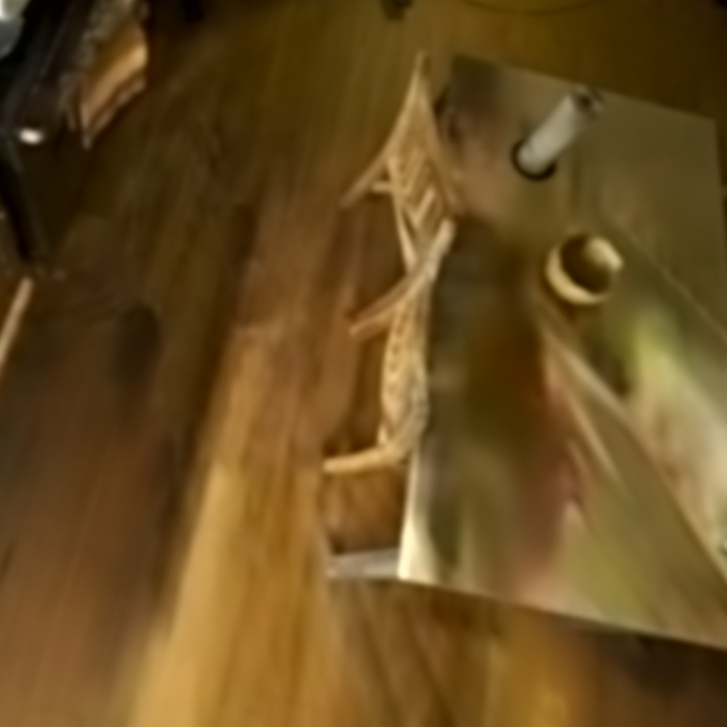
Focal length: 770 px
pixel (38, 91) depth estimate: 5.0ft
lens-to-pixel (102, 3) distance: 5.4ft
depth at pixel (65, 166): 6.2ft
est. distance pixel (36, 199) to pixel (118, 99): 1.3ft
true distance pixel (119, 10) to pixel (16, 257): 2.5ft
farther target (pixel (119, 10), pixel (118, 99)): pixel (118, 99)
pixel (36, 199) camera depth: 5.7ft
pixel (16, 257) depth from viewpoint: 6.6ft
